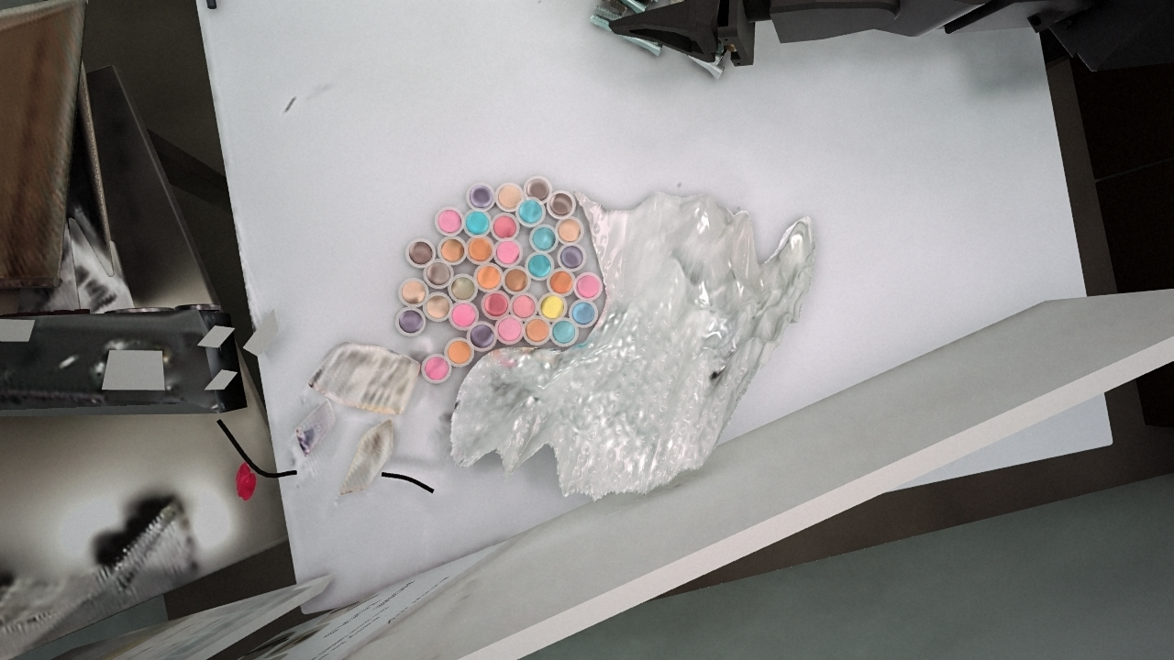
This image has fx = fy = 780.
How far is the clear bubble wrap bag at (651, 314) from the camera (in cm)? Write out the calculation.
Physical size ≈ 27.4 cm
Opposite edges: (558, 475), (717, 203)
Apparent size = √((717 − 558)² + (475 − 203)²) = 315 px
Distance = focal length × physical size / apparent size = 780 × 27.4 / 315 = 67.8 cm
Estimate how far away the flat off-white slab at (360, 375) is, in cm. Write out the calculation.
Physical size ≈ 7.8 cm
Opposite edges: (321, 366), (412, 387)
Apparent size = √((412 − 321)² + (387 − 366)²) = 93 px
Distance = focal length × physical size / apparent size = 780 × 7.8 / 93 = 65.4 cm
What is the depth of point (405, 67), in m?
0.677
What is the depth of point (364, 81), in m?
0.673
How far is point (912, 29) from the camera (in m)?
0.552
